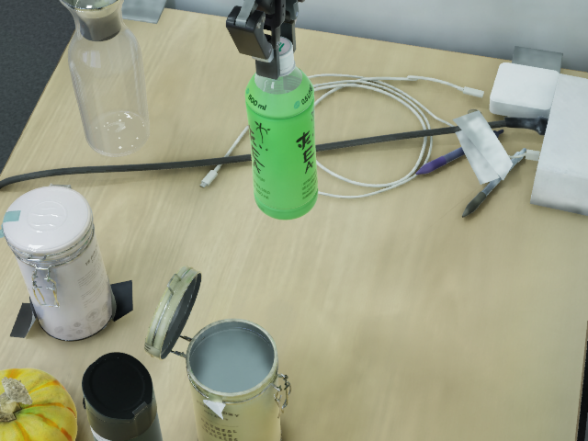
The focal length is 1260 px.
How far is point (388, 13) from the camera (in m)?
1.730
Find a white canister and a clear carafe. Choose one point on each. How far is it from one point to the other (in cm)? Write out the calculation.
White canister: pixel (50, 264), depth ≈ 131.1 cm
Clear carafe: pixel (116, 76), depth ≈ 148.6 cm
Difference across the image ≈ 22.0 cm
Depth difference = 148.6 − 131.1 = 17.5 cm
Distance = √(difference across the image² + depth difference²) = √(22.0² + 17.5²) = 28.1 cm
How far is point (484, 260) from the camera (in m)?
1.490
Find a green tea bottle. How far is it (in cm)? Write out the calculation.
Position in the image: (278, 145)
Edge pixels: (250, 145), (314, 142)
Apparent span = √((314 − 250)² + (145 − 142)²) = 64 px
Actual span ≈ 6.3 cm
Distance = focal length × actual span / apparent span = 1260 × 6.3 / 64 = 124.0 cm
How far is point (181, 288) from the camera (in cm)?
116.9
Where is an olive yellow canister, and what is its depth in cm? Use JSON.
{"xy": [245, 412], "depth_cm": 122.6}
